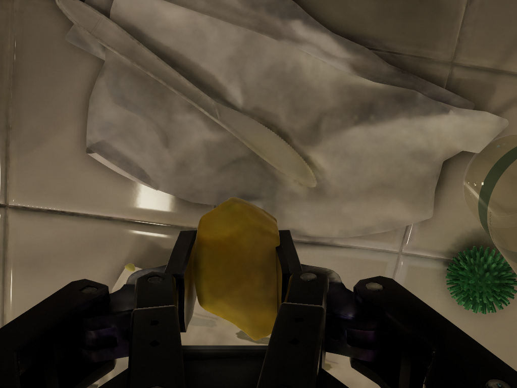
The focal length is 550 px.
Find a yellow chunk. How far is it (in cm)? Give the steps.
Location: (225, 270)
Opposite edges: (233, 324), (238, 198)
Span in pixels = sqrt((238 - 233)^2 + (324 - 198)^2) = 126 px
Real span: about 4.5 cm
Depth = focal length * real span / span in pixels = 550 * 4.5 / 126 = 19.6 cm
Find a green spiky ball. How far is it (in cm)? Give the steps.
Location: (473, 286)
Opposite edges: (459, 252), (501, 309)
Span in pixels = sqrt((501 - 459)^2 + (309 - 252)^2) = 71 px
Real span: about 3.7 cm
Depth = focal length * real span / span in pixels = 550 * 3.7 / 71 = 28.7 cm
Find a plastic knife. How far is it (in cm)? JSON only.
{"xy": [252, 138], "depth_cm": 28.4}
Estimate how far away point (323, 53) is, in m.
0.270
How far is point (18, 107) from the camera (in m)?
0.280
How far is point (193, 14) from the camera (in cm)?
25.8
